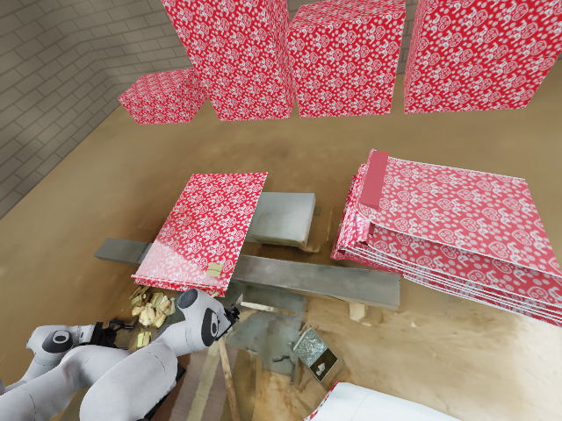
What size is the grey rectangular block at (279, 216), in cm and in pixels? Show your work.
Physical size ~ 33.0 cm
Edge pixels: (253, 214), (311, 220)
Apparent size = sqrt((311 - 253)**2 + (220 - 214)**2) = 58 px
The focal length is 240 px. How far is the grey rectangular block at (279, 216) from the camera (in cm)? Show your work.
Depth = focal length * physical size / apparent size = 240 * 33.0 / 58 = 136.6 cm
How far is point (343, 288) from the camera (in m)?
0.965
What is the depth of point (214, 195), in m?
1.493
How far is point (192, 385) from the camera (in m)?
0.981
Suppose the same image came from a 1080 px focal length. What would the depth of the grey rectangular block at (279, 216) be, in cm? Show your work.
Depth = focal length * physical size / apparent size = 1080 * 33.0 / 58 = 614.5 cm
